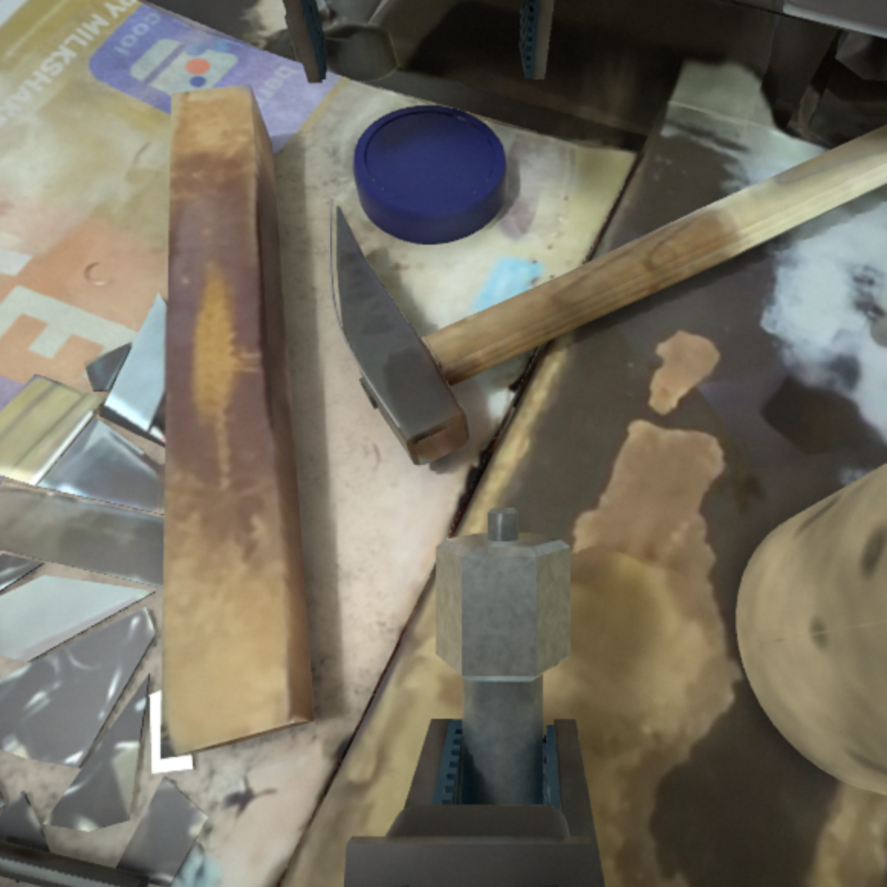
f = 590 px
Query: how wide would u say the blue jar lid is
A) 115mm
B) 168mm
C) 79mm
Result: C) 79mm
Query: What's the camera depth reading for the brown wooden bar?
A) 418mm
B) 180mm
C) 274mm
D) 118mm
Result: C) 274mm
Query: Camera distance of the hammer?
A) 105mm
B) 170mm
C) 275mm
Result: C) 275mm
